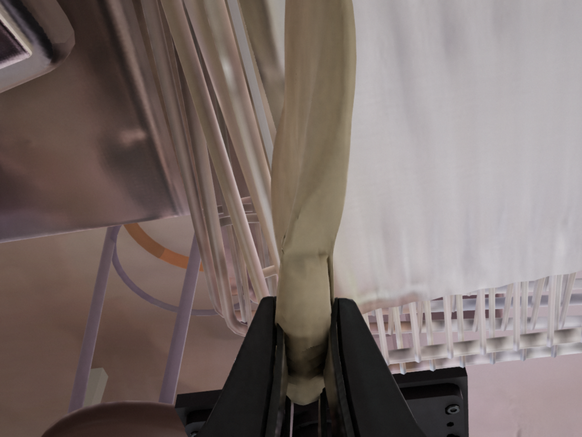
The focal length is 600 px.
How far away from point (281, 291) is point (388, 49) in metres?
0.10

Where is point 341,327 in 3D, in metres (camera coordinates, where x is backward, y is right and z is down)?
(-0.099, 0.008, 0.018)

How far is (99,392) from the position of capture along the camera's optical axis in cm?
155.4

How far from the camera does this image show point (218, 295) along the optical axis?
31.5 cm

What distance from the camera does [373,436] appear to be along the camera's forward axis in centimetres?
7.5

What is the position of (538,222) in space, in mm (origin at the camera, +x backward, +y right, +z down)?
(-214, 89, 1)

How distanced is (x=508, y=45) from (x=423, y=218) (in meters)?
0.07

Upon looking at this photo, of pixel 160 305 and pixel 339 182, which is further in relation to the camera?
pixel 160 305

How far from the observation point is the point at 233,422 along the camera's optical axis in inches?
3.02

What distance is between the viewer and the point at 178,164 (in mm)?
311

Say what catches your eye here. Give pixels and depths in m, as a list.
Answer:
- dough wrapper (307, 223): 0.098 m
- wire tray (162, 67): 0.236 m
- brown round disc (135, 415): 0.676 m

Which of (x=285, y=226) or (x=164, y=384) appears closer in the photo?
(x=285, y=226)

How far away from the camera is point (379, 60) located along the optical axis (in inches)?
6.98

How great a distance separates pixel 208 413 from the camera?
1.415 feet

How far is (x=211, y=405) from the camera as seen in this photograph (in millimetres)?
432

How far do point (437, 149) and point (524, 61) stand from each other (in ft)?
0.12

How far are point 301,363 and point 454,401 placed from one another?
13.66 inches

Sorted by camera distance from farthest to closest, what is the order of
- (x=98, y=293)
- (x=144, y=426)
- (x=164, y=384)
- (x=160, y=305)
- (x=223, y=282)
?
(x=160, y=305), (x=98, y=293), (x=164, y=384), (x=144, y=426), (x=223, y=282)
